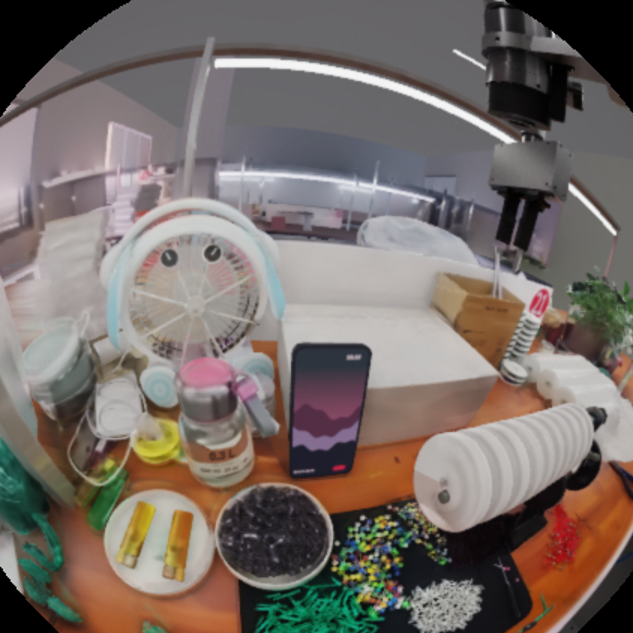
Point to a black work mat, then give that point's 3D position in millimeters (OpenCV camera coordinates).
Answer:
(399,629), at (74, 270, 107)

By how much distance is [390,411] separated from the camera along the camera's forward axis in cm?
29.5

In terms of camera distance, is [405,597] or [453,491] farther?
[405,597]

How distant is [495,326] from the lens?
0.459m

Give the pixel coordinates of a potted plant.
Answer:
(609, 309)

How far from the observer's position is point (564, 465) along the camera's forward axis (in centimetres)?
10.7

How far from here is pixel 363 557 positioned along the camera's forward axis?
6.96 inches

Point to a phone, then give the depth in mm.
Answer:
[330,396], 253 mm

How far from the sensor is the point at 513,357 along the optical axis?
0.545 metres

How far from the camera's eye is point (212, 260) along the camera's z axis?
329 mm

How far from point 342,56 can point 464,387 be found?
87.3cm

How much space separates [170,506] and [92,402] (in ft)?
0.764

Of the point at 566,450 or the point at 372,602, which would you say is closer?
the point at 566,450

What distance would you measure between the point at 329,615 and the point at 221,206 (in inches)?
18.65

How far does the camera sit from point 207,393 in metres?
0.198

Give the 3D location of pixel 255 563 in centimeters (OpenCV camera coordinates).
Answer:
(-5.6, 21.9, 16.3)

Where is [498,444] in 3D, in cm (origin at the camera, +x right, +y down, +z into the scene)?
(9.5, 6.4, 10.5)

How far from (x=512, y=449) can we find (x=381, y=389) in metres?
0.171

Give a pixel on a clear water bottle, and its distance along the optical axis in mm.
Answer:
[215,467], 223 mm

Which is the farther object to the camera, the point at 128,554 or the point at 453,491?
the point at 128,554

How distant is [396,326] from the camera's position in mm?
416
